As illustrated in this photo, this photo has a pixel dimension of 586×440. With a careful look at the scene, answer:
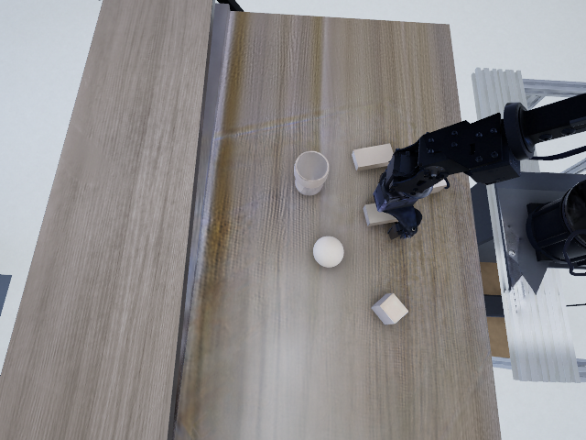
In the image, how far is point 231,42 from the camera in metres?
0.624

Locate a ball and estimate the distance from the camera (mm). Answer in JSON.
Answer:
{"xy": [326, 256], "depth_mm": 472}

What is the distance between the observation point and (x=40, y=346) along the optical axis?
337 millimetres

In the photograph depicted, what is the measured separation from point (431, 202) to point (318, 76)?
11.12 inches

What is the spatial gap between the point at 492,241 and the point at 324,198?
0.544m

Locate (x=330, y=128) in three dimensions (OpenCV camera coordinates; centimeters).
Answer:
(6.2, -14.8, 57.7)

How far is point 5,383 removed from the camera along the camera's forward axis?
1.072ft

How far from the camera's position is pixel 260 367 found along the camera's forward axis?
1.518 ft

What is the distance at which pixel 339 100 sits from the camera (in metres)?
0.594

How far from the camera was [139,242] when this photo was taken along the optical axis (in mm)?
372

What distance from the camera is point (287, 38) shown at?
2.068 ft

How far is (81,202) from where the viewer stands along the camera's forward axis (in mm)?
383

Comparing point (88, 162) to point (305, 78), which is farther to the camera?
point (305, 78)

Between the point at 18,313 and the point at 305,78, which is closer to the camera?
the point at 18,313

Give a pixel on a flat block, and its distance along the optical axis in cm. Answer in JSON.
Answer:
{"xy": [376, 157], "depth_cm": 54.6}

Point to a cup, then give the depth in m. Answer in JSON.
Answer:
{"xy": [306, 181], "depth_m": 0.487}

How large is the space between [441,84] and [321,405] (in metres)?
0.540

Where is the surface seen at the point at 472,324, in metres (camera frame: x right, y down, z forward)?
(0.247, 0.144, 0.488)

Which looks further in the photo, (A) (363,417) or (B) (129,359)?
(A) (363,417)

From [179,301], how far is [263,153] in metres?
0.283
